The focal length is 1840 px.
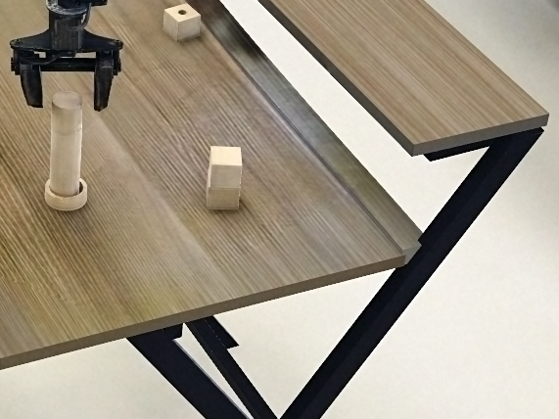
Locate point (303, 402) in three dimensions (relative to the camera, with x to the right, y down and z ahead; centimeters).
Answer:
(2.4, 19.1, 181.8)

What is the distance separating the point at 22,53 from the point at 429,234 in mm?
424

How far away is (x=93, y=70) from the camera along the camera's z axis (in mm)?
1690

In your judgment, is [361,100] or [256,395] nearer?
[361,100]

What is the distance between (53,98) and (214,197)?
0.19 m

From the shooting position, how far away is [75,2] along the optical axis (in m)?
1.63

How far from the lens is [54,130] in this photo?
172.4 centimetres

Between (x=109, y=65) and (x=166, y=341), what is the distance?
259 millimetres

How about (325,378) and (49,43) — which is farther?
(325,378)

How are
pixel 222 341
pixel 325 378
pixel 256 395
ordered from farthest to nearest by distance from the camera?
pixel 222 341, pixel 256 395, pixel 325 378

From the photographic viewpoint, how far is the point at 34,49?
166.5cm

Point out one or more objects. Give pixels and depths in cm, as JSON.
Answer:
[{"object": "thick pale cylinder", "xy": [69, 159], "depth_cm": 174.0}, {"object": "pale ring", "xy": [82, 199], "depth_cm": 177.3}, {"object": "square block", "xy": [182, 19], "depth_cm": 201.4}]

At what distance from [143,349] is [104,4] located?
0.32m

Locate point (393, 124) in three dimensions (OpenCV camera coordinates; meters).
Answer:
(0.105, -0.079, 1.704)

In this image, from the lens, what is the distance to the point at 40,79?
1678 mm

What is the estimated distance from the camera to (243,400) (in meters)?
2.47

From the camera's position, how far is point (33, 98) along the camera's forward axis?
66.56 inches

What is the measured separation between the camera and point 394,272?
1.78 metres
